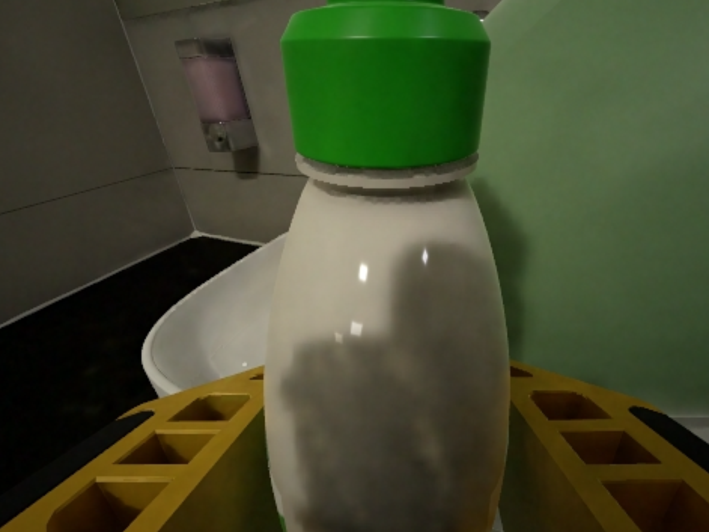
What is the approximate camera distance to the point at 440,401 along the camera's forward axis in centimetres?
4.0

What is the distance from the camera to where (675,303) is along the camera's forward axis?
9.8cm

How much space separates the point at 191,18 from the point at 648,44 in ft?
2.237

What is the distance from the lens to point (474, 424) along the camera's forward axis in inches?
1.64

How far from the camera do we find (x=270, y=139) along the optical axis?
600mm

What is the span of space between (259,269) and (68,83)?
49.2cm

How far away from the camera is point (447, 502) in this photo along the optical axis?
0.144ft

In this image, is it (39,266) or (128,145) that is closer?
(39,266)

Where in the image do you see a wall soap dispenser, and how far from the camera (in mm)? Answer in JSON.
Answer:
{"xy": [222, 94], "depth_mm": 546}

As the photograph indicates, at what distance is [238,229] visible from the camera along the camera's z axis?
0.769 m

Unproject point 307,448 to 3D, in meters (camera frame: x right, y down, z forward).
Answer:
(-0.005, 0.022, 0.044)

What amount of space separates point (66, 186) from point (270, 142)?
34.8 cm

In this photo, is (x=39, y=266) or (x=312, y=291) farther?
(x=39, y=266)

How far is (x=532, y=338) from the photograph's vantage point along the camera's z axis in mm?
136

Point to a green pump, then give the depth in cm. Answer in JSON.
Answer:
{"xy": [371, 88], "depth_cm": 3.5}

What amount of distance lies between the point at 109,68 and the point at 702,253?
0.850 metres

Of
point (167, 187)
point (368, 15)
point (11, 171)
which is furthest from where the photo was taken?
point (167, 187)

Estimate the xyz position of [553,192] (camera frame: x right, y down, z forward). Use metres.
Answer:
(0.072, -0.027, 0.110)

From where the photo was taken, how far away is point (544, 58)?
110mm
